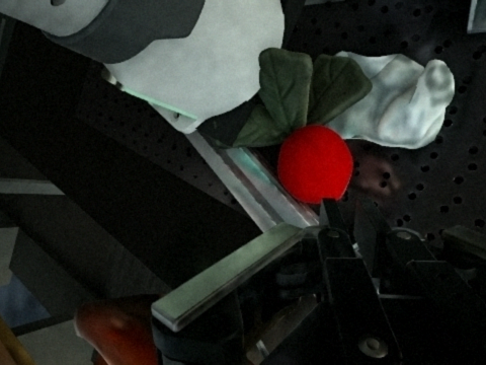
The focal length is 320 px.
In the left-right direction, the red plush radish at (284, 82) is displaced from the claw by 33 mm left.
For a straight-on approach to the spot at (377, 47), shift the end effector 52 mm right and 91 mm up.
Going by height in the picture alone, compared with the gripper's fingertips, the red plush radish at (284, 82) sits higher.
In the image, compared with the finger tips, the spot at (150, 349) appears lower.
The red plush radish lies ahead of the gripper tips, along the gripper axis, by 129 mm.
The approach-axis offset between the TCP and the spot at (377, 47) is 171 mm.
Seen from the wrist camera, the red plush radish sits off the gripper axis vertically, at 61 mm up.
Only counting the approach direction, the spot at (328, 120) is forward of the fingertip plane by 139 mm.
